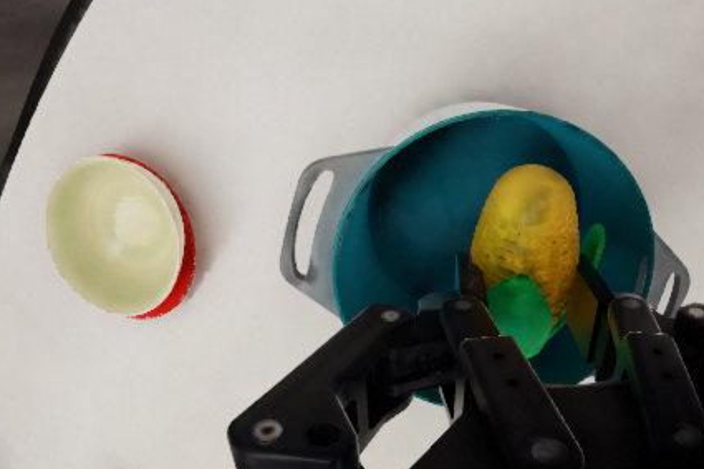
whats the distance gripper tips -> the small pale green bowl @ (110, 214)
In inches, please. Round it. Don't use digits.
=> Eight inches.
